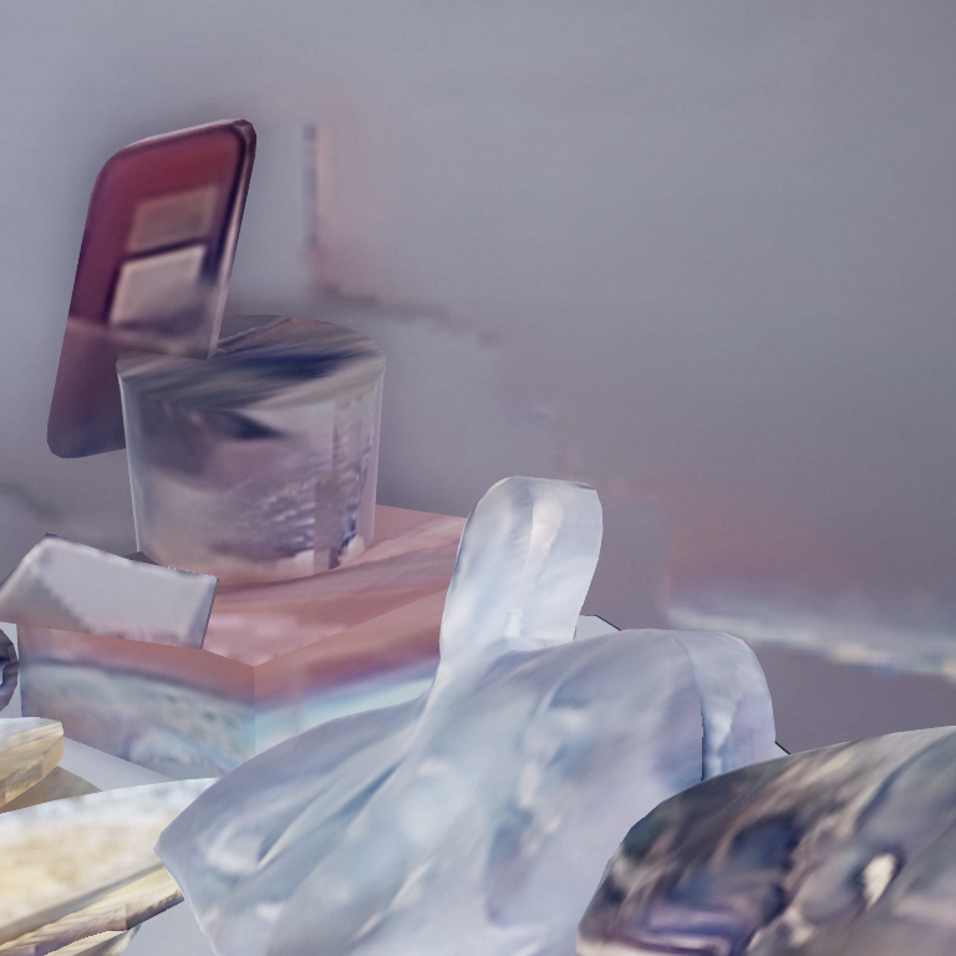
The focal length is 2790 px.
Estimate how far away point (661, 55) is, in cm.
98.2
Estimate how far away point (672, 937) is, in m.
0.66
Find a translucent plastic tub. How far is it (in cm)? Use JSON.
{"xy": [230, 487], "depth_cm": 95.3}
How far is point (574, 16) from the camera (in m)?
0.98
